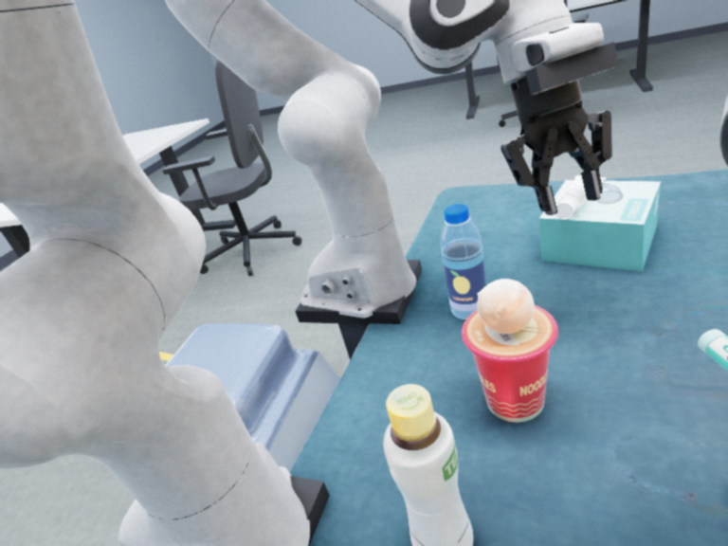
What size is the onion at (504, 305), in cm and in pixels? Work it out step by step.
Real size ≈ 6.2 cm
Edge pixels: (485, 286), (525, 326)
Size in pixels = √((525 - 485)² + (326 - 286)²) = 57 px
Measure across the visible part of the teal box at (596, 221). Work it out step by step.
Real size ≈ 21.1 cm
Edge pixels: (540, 216), (656, 227)
Size in pixels = √((656 - 540)² + (227 - 216)²) = 117 px
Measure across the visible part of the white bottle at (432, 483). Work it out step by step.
Real size ≈ 5.3 cm
Edge pixels: (400, 491), (457, 478)
Size in pixels = √((457 - 400)² + (491 - 478)²) = 58 px
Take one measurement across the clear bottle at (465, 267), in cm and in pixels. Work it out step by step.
Real size ≈ 6.2 cm
Edge pixels: (444, 271), (484, 265)
Size in pixels = √((484 - 444)² + (271 - 265)²) = 40 px
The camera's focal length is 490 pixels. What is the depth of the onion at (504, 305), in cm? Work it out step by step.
Depth = focal length × real size / size in pixels = 490 × 6.2 / 57 = 53.3 cm
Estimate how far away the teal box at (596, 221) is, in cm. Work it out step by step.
Depth = focal length × real size / size in pixels = 490 × 21.1 / 117 = 88.4 cm
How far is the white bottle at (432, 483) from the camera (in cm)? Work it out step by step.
Depth = focal length × real size / size in pixels = 490 × 5.3 / 58 = 44.8 cm
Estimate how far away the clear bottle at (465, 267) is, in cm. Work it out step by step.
Depth = focal length × real size / size in pixels = 490 × 6.2 / 40 = 76.0 cm
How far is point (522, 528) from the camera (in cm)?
50.5
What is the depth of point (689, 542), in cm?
45.9
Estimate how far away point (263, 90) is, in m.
0.748
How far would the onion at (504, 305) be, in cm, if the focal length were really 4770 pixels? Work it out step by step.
Depth = focal length × real size / size in pixels = 4770 × 6.2 / 57 = 518.8 cm
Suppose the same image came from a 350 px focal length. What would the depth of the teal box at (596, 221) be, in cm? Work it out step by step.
Depth = focal length × real size / size in pixels = 350 × 21.1 / 117 = 63.1 cm
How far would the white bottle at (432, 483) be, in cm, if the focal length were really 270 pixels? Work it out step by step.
Depth = focal length × real size / size in pixels = 270 × 5.3 / 58 = 24.7 cm
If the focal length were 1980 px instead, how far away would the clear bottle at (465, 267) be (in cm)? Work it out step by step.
Depth = focal length × real size / size in pixels = 1980 × 6.2 / 40 = 306.9 cm
